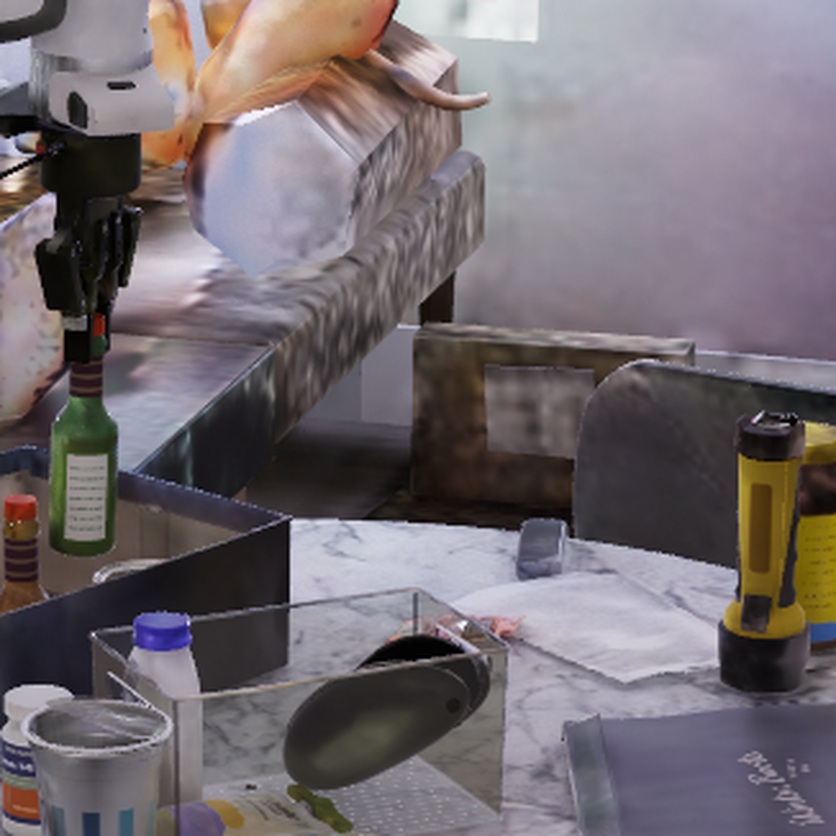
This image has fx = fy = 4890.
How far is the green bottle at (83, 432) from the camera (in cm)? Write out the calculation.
Real size ≈ 14.2 cm
Opposite edges: (83, 364), (83, 556)
Size in pixels = 556 − 364 = 192 px
Distance = focal length × real size ÷ size in pixels = 4890 × 14.2 ÷ 192 = 361.7 cm
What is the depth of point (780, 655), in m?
3.564
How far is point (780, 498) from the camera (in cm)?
354.0
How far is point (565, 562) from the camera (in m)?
3.868
